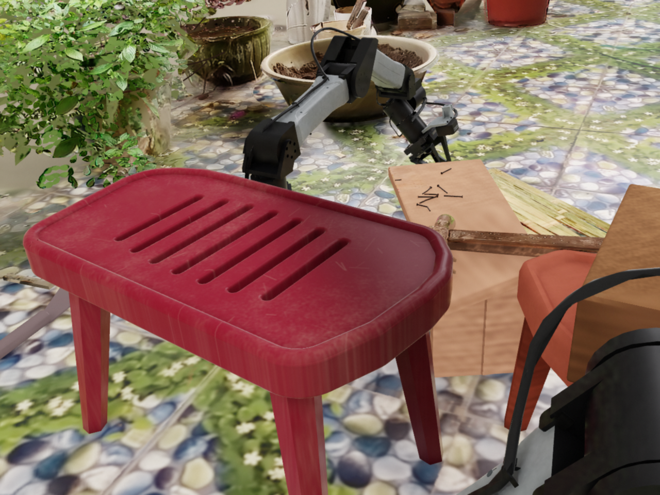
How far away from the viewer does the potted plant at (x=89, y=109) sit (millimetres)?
About 1764 mm
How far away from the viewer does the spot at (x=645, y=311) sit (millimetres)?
About 557 mm
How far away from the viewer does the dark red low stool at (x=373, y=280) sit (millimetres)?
About 702 mm
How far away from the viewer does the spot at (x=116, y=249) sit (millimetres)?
About 796 mm
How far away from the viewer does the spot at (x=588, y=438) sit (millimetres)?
About 279 mm
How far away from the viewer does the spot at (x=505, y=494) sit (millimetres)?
About 309 mm
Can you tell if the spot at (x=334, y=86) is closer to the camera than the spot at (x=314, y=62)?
Yes
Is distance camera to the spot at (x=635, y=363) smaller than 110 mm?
No
